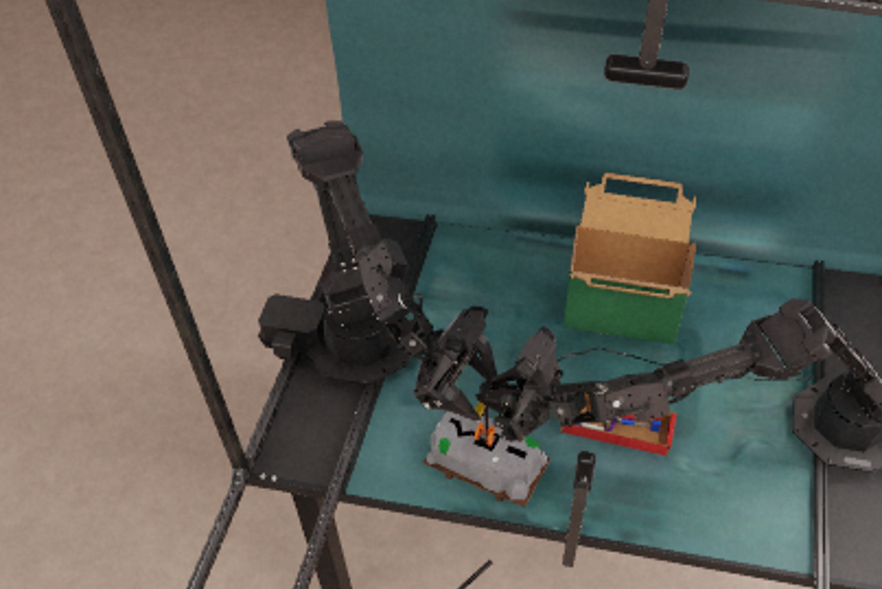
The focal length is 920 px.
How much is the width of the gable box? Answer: Around 0.24 m, I'd say.
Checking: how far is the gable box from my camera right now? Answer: Maybe 1.80 m.
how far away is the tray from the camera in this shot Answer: The tray sits about 1.67 m away.
